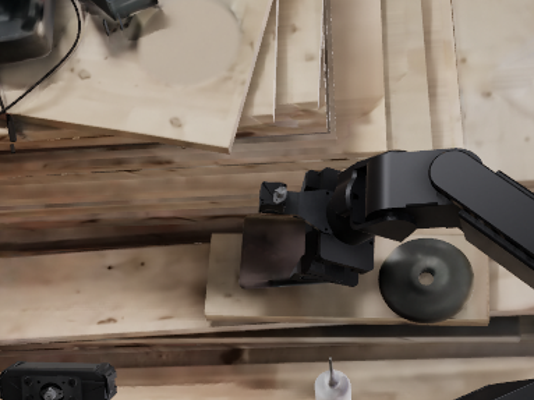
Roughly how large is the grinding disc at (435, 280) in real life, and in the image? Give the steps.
Physical size: about 10.4 cm
Edges: (377, 280), (474, 280)
Apparent size = 474 - 377 = 97 px
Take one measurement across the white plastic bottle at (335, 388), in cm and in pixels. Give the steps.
Physical size: about 3.9 cm
Edges: (315, 388), (351, 388)
Apparent size = 351 - 315 = 36 px
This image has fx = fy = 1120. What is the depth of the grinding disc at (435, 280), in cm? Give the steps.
Distance from the camera = focal length * physical size / apparent size = 1120 * 10.4 / 97 = 120.1 cm
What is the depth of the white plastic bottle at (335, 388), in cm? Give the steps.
Distance from the camera = focal length * physical size / apparent size = 1120 * 3.9 / 36 = 121.3 cm
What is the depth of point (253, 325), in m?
1.292
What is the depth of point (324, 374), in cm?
125.0
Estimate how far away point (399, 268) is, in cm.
125.5
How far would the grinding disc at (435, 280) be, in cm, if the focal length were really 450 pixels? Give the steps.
Distance from the camera = focal length * physical size / apparent size = 450 * 10.4 / 97 = 48.2 cm
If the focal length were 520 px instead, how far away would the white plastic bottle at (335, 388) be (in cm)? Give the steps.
Distance from the camera = focal length * physical size / apparent size = 520 * 3.9 / 36 = 56.3 cm
